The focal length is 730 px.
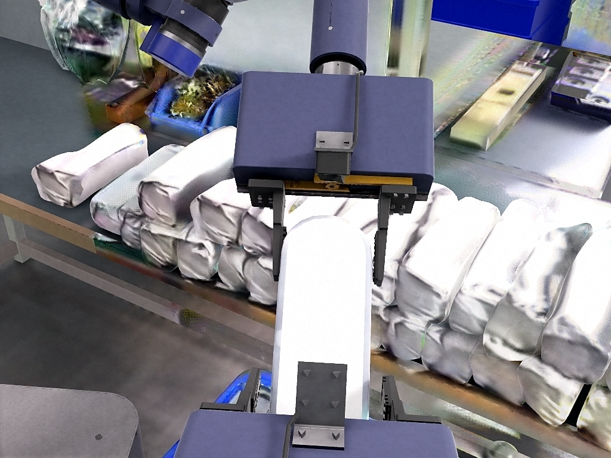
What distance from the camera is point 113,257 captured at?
43.01 inches

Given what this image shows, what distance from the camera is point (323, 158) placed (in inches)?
19.76

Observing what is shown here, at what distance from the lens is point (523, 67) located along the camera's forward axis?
160.0cm

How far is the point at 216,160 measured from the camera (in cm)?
103.8

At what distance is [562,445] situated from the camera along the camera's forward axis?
825 millimetres

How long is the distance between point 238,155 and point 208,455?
240 mm

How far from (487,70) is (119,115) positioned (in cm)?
82.8

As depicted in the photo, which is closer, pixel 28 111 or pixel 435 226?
pixel 435 226

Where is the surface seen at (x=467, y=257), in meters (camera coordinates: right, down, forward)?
(0.192, 0.034, 0.858)

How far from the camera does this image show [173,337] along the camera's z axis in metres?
1.972

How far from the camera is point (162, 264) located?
40.36 inches

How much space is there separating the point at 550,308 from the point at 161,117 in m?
0.824

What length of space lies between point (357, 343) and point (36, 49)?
4.794 ft

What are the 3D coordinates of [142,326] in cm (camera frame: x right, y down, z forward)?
(-44.9, 26.9, 200.4)

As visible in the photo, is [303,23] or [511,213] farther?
[303,23]

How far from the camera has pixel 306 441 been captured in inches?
14.93

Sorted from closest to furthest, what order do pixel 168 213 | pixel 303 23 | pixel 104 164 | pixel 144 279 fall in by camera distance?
pixel 168 213 < pixel 104 164 < pixel 303 23 < pixel 144 279

